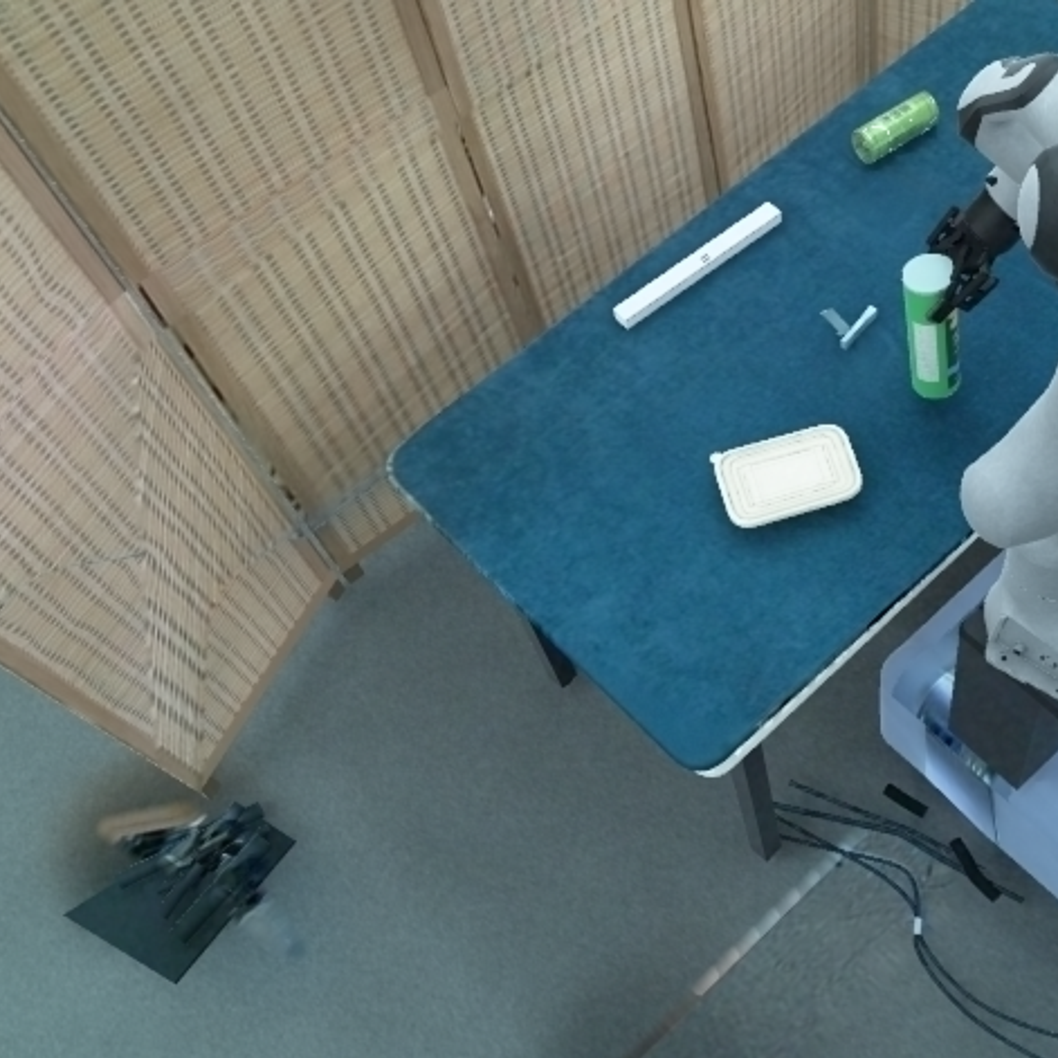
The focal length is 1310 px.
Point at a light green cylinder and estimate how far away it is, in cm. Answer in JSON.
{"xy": [922, 104], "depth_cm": 204.6}
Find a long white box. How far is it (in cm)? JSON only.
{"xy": [719, 248], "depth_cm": 199.9}
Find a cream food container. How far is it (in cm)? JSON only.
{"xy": [818, 457], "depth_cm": 178.2}
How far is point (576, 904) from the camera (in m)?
2.306
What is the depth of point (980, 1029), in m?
2.138
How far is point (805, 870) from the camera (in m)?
2.290
